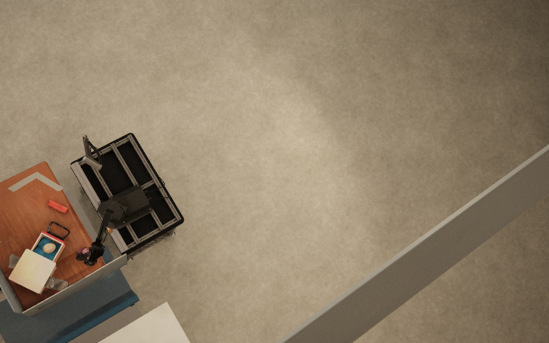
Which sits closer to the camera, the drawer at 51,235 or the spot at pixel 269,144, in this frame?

the drawer at 51,235

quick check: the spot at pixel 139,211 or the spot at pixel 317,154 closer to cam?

the spot at pixel 139,211

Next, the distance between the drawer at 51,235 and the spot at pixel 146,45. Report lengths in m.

about 1.58 meters

